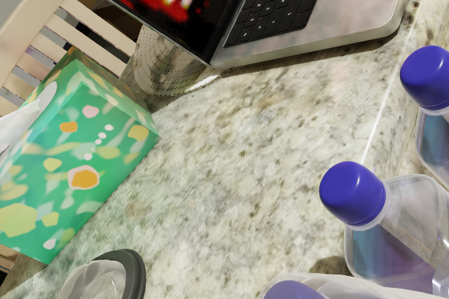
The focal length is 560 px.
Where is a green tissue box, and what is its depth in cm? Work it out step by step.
Position in the image: (40, 146)
Opposite edges: (7, 114), (104, 201)
Apparent size = sqrt((104 - 7)^2 + (201 - 114)^2) = 130 px
Actual size: about 13.3 cm
Depth = focal length * actual size / apparent size = 560 * 13.3 / 130 = 57.3 cm
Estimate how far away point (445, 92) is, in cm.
29.1
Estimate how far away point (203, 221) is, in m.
0.459
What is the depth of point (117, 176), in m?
0.586
